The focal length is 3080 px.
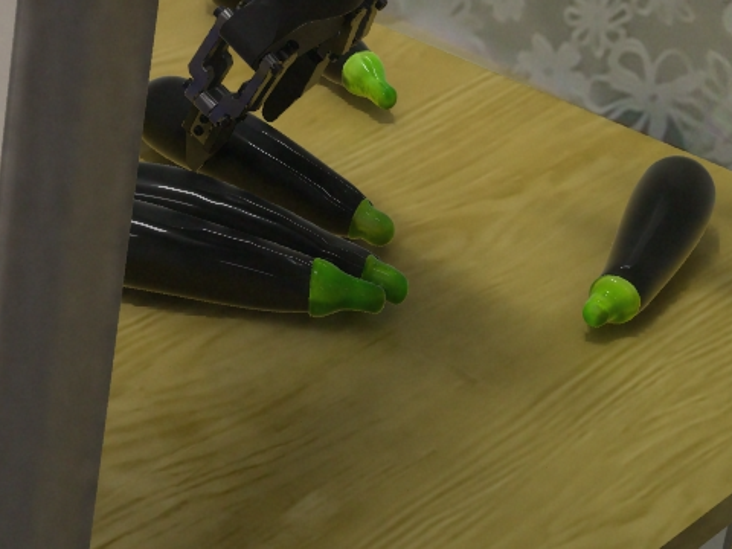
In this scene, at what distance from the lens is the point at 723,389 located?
1.468 m

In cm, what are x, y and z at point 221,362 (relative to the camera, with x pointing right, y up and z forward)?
(-6.7, -4.1, 142.0)

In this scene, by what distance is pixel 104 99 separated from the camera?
51.6cm

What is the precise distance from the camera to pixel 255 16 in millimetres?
1456

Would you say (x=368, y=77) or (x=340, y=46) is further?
(x=368, y=77)

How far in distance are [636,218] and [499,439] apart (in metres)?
0.191

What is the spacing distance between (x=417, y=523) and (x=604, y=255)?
29.2cm

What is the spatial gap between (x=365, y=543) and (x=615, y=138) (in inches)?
18.07

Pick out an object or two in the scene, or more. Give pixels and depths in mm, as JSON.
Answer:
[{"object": "dark purple eggplant", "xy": [199, 261], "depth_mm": 1444}]

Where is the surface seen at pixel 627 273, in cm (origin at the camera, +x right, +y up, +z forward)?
(12.7, 0.0, 149.7)

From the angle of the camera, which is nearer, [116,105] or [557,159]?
[116,105]

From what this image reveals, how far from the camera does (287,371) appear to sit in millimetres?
1422

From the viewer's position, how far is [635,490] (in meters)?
1.375

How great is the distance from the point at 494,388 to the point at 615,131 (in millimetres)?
310

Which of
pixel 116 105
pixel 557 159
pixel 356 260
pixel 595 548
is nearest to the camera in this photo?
pixel 116 105

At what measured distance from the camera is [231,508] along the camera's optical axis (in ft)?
4.307

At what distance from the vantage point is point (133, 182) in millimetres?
531

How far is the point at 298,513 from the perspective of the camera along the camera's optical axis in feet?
4.322
